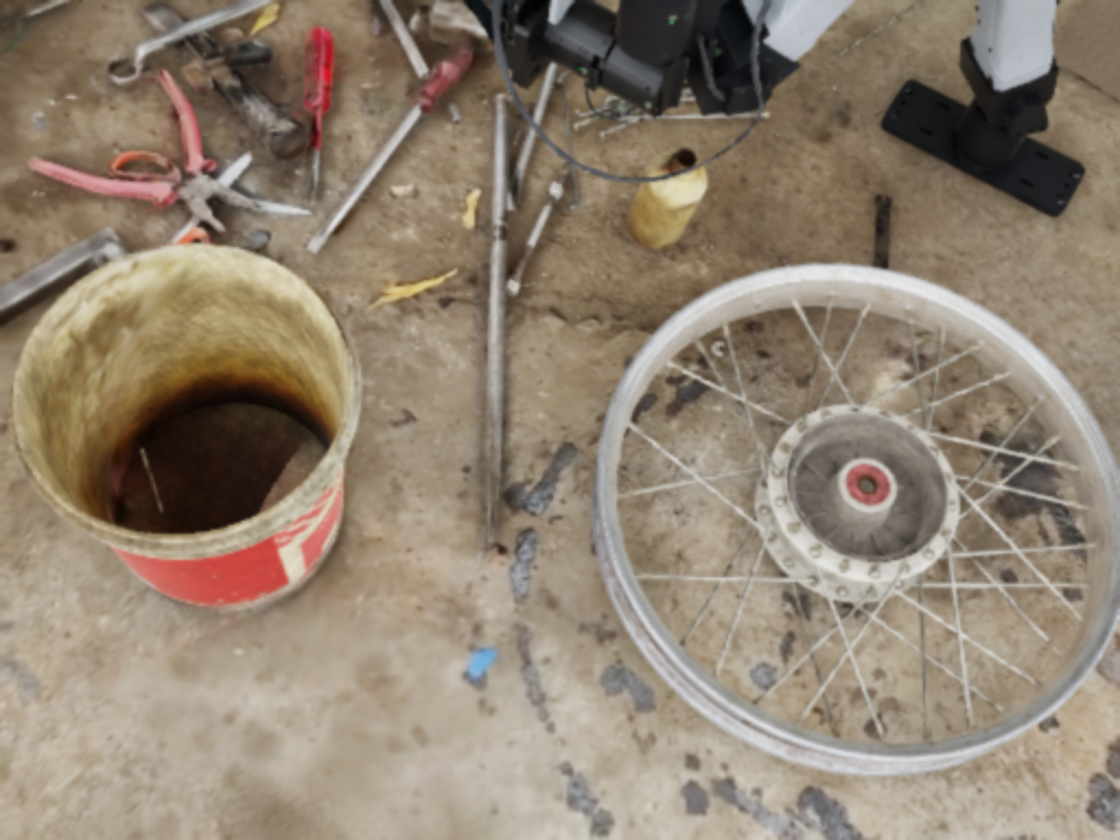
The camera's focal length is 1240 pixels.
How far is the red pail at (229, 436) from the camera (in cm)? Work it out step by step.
True size ≈ 25.3 cm
Edge pixels: (59, 297), (338, 525)
Size in pixels = √((338 - 59)² + (525 - 297)²) = 360 px
Distance from the camera = focal length × true size / size in pixels = 1240 × 25.3 / 360 = 87.1 cm
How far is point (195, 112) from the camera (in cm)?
119.2
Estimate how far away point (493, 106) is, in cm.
122.7
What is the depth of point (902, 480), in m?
1.01
